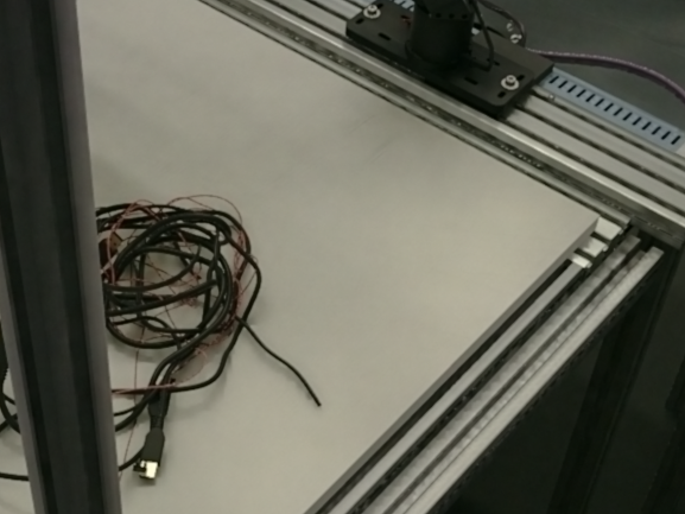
### depth of the point at (x=483, y=484)
A) 194 cm
B) 125 cm
A) 194 cm

### Compare the depth of the long black data cable @ (x=156, y=408) and the point at (x=46, y=302); which is closer to the camera?
A) the long black data cable @ (x=156, y=408)
B) the point at (x=46, y=302)
B) the point at (x=46, y=302)

### How much distance separates the camera from the point at (x=129, y=75)?
A) 88 cm
B) 205 cm
C) 58 cm
D) 134 cm
D) 134 cm

